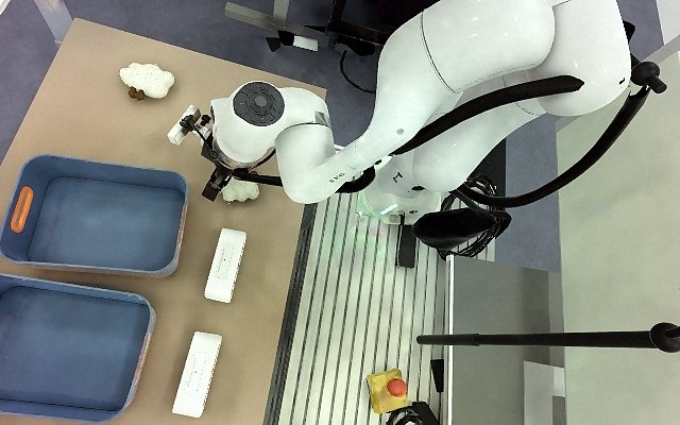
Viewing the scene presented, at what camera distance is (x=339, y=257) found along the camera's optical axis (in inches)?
41.59

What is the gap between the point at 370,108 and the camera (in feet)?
6.966

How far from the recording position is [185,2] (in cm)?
204.3

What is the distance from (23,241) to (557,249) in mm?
2228

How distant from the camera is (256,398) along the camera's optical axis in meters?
0.774

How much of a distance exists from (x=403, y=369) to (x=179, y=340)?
53.9 centimetres

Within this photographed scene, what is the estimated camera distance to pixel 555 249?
2.140m

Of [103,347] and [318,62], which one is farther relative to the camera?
[318,62]

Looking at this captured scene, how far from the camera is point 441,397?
1.008m

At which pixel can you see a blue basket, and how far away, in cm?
(72, 209), 78.8 cm

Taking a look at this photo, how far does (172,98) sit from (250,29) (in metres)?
1.353

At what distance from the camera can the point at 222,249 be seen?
30.62 inches

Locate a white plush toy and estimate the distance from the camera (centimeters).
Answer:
[156, 83], 88.8 centimeters

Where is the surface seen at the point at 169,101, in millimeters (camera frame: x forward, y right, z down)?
(921, -387, -252)

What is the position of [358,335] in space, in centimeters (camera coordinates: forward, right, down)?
(100.6, 4.6, 30.4)

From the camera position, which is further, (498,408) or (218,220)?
(498,408)

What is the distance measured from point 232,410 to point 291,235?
1.180 feet

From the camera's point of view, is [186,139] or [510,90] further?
[186,139]

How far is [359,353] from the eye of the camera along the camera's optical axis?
3.258 ft

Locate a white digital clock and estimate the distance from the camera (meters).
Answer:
(197, 388), 0.693 meters
